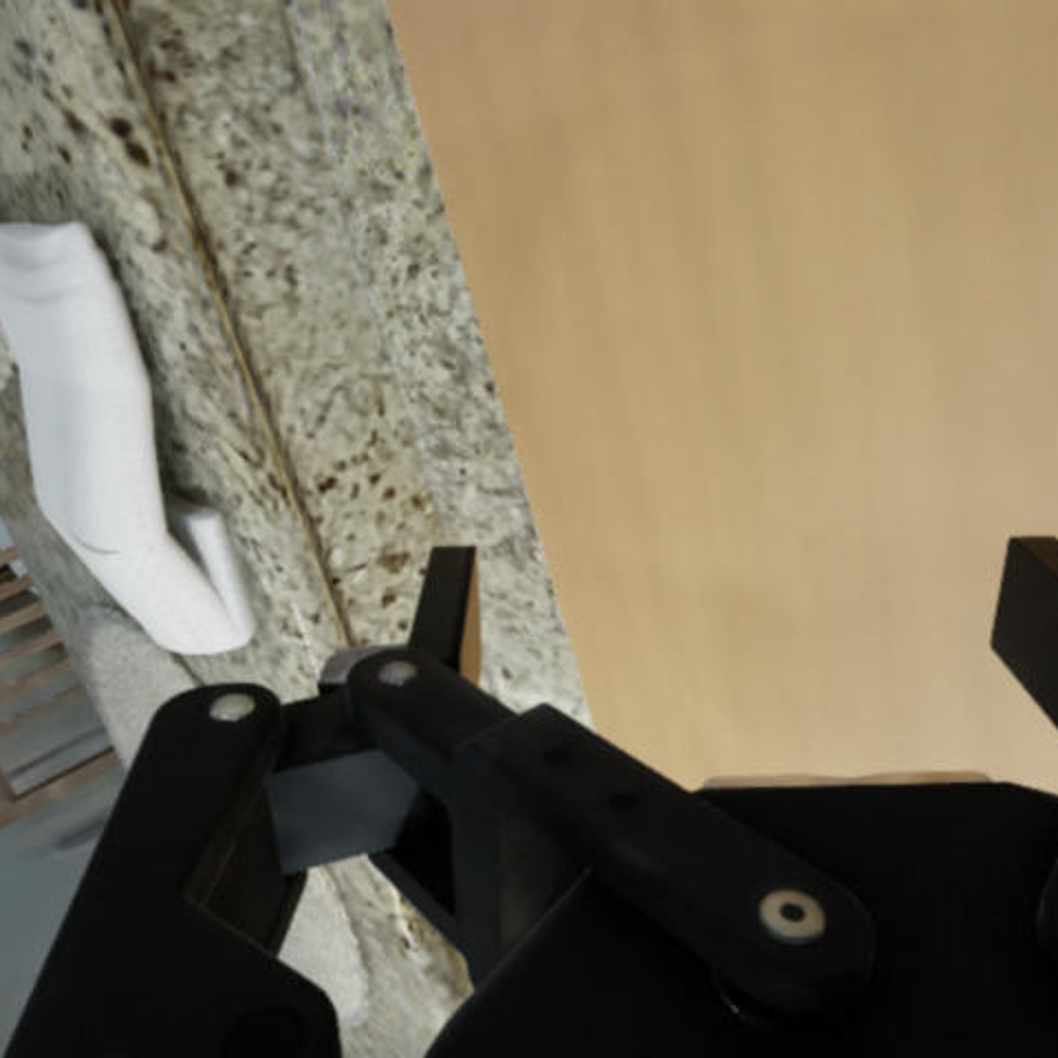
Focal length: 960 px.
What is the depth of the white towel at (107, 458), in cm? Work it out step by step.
Real size ≈ 22.9 cm
Endpoints: (3, 222), (194, 654)
Apparent size = √((194 − 3)² + (654 − 222)²) = 472 px
Distance = focal length × real size ÷ apparent size = 960 × 22.9 ÷ 472 = 46.6 cm
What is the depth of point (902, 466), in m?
0.298
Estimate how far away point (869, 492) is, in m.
0.311
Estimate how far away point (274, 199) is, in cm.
47.6
